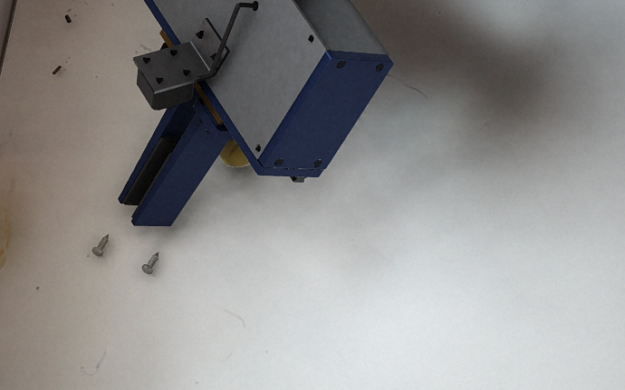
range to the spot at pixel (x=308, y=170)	1.3 metres
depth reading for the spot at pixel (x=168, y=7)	1.4 metres
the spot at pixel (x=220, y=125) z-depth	1.3 metres
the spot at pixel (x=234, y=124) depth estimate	1.3 metres
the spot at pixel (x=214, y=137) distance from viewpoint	1.3 metres
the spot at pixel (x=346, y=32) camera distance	1.3 metres
